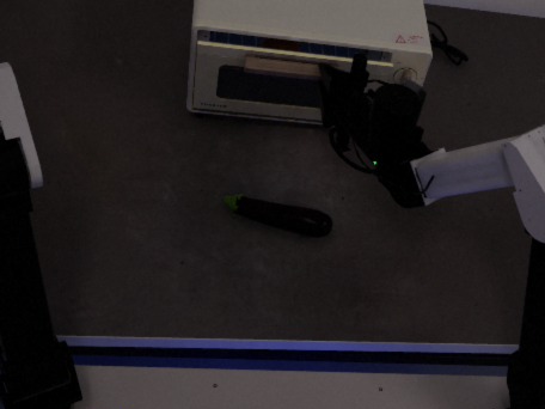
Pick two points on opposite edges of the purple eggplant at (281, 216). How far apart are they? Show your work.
True size ≈ 15.9 cm
Endpoints: (228, 206), (333, 227)
Size in pixels = √((333 − 228)² + (227 − 206)²) = 107 px
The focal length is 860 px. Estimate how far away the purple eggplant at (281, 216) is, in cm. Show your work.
Depth = focal length × true size ÷ size in pixels = 860 × 15.9 ÷ 107 = 127.8 cm
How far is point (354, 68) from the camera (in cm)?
117.9
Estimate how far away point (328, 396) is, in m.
1.135
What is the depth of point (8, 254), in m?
0.831
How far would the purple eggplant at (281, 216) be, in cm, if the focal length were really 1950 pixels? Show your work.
Depth = focal length × true size ÷ size in pixels = 1950 × 15.9 ÷ 107 = 289.8 cm
